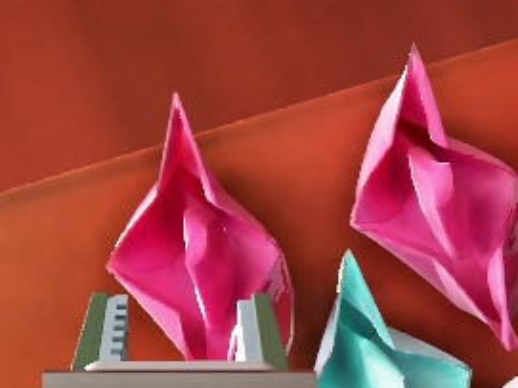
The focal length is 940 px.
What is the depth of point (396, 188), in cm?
25.5
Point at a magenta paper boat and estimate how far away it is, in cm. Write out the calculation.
Position in the image: (494, 258)
Edge pixels: (392, 252), (504, 164)
Apparent size = √((504 − 392)² + (252 − 164)²) = 142 px
Physical size ≈ 3.8 cm
Depth = focal length × physical size ÷ apparent size = 940 × 3.8 ÷ 142 = 25.2 cm
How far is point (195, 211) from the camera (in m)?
0.241
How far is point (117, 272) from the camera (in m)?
0.241
